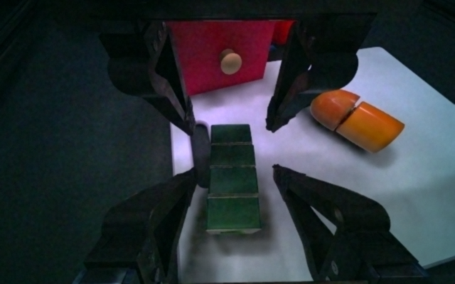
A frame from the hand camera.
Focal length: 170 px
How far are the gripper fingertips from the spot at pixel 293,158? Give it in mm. 70 mm
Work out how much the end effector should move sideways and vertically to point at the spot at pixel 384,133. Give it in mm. right 135 mm, up 25 mm
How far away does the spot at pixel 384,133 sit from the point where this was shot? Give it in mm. 156 mm
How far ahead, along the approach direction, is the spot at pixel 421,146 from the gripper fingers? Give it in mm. 42 mm
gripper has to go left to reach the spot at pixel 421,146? no
